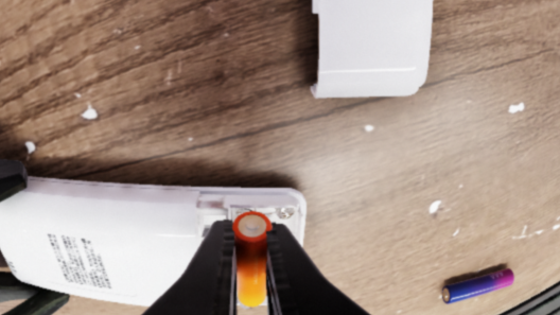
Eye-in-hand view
Along the gripper's pointing direction, how far is the fingertip plane from the blue-purple battery seen at (496, 278)?
1: 3.1 centimeters
2: 1.6 centimeters
=> 2
Which side of the fingers is the blue-purple battery seen at (496, 278) on, and how far over?
1: left by 12.8 centimeters
2: right by 12.8 centimeters
=> 2
End effector frame, image vertical: up or down toward the blue-purple battery seen at (496, 278)?
1: up
2: down
=> 2
